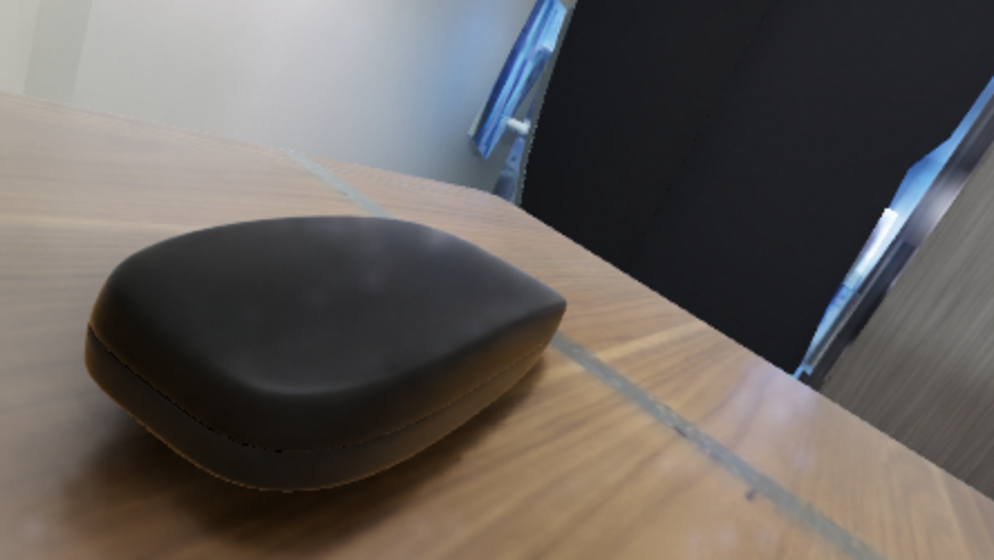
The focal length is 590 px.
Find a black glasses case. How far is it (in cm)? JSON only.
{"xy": [392, 366], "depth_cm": 10.7}
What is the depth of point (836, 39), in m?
1.41
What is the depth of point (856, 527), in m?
0.23
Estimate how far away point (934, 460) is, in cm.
141.1
